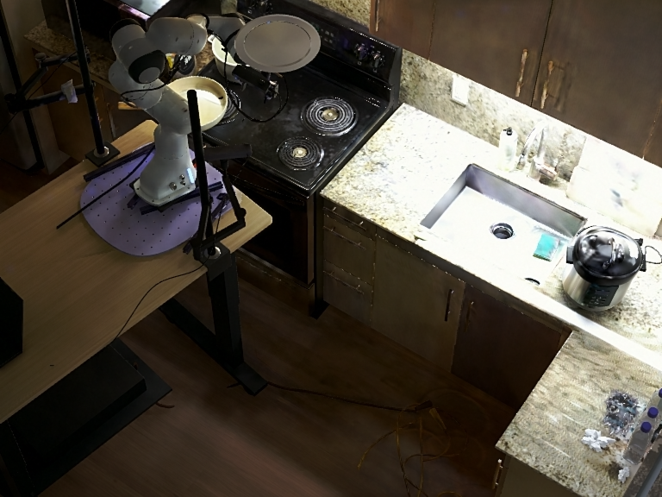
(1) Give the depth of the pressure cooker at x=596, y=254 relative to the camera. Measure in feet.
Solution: 12.8
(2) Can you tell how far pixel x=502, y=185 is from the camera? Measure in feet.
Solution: 14.6
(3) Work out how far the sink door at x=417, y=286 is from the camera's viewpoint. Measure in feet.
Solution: 14.6
